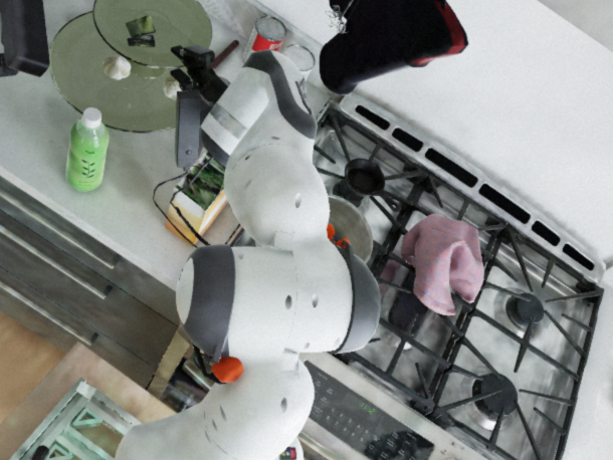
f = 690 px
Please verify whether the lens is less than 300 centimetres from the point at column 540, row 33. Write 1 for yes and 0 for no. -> 1
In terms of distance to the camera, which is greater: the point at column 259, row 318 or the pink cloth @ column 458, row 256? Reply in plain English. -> The pink cloth @ column 458, row 256.
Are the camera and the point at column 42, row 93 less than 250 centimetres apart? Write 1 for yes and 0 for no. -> 1
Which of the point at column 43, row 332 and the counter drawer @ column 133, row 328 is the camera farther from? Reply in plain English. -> The point at column 43, row 332 lies farther out.
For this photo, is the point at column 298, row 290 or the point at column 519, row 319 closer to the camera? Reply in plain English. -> It's the point at column 298, row 290.
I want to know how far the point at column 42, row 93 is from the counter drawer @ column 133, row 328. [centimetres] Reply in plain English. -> Around 56 centimetres, point to point.
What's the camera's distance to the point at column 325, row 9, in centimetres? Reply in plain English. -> That's 150 centimetres.
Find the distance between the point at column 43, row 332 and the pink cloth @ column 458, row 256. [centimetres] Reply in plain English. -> Somewhere around 119 centimetres.
